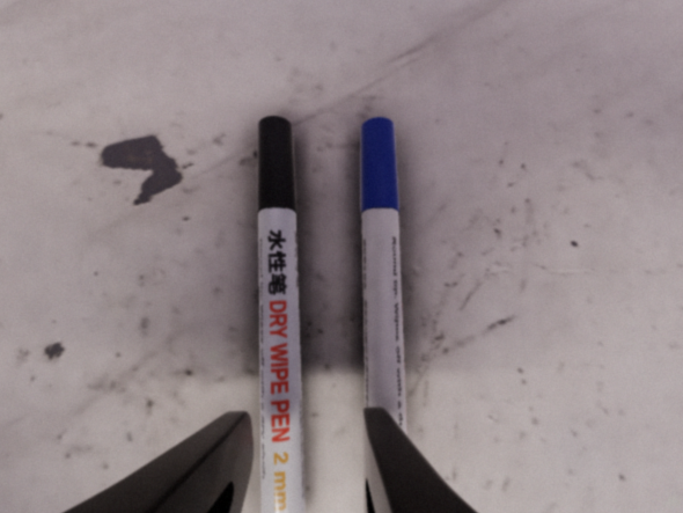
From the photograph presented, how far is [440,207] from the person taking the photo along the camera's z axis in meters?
0.11

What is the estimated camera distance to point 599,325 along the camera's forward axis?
0.11m

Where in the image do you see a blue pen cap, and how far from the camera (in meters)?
(373,196), 0.099 meters

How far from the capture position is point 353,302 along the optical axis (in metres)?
0.11

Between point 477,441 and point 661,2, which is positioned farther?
point 661,2

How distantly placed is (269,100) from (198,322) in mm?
92

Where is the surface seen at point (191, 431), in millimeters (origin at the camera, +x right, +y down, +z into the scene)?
(-51, 59, 97)

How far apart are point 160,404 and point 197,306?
0.03m

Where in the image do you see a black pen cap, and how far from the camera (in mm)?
[279,153], 100 mm

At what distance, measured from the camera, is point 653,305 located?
112 mm

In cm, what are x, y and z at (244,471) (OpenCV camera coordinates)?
(-2.2, 4.9, 6.6)

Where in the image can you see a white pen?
[273,320]

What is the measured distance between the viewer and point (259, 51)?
0.396 ft

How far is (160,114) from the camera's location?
114 mm

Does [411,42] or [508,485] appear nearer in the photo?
[508,485]

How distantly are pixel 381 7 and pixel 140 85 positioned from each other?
4.27 inches

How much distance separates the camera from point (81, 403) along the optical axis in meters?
0.10

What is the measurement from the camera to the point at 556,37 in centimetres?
12.9

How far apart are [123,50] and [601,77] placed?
0.20 meters
